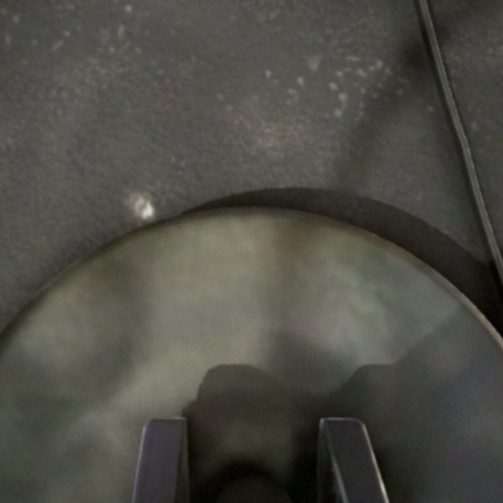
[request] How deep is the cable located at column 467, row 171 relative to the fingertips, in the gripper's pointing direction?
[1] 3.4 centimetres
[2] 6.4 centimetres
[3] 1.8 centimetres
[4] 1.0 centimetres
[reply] [2]
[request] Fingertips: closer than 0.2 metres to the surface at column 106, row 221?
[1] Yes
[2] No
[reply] [1]
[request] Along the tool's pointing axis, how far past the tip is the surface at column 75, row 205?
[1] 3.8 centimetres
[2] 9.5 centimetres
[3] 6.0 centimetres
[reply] [3]
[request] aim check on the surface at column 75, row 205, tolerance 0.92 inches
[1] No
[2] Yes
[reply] [1]
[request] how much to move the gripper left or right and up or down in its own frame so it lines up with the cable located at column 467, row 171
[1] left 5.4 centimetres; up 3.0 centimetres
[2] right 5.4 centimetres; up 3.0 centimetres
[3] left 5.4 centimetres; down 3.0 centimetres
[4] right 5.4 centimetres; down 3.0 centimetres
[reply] [2]
